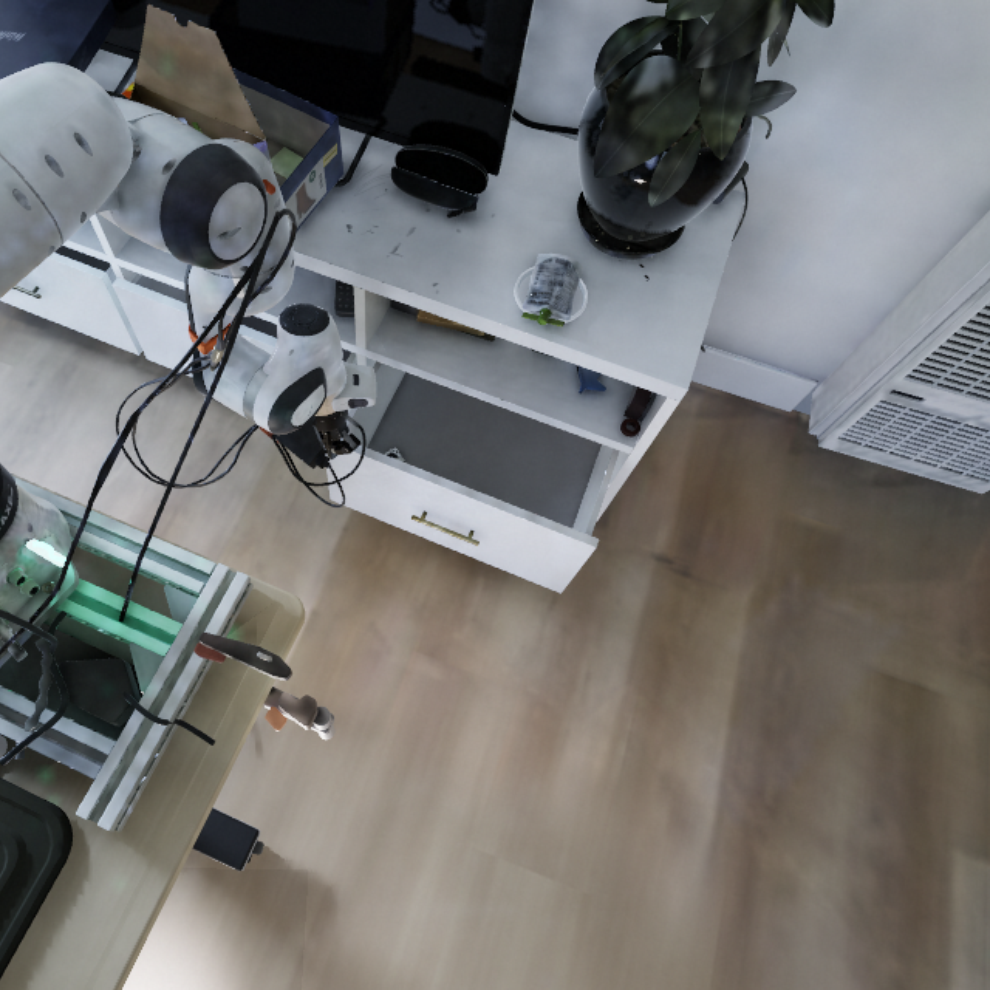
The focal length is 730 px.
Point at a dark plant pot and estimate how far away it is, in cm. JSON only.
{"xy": [679, 116], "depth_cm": 89.8}
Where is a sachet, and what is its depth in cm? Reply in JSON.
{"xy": [549, 277], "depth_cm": 114.7}
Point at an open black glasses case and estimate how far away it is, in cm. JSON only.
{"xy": [424, 178], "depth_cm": 119.1}
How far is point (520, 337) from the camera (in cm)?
114.8
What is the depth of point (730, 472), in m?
1.711
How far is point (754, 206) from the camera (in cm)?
136.9
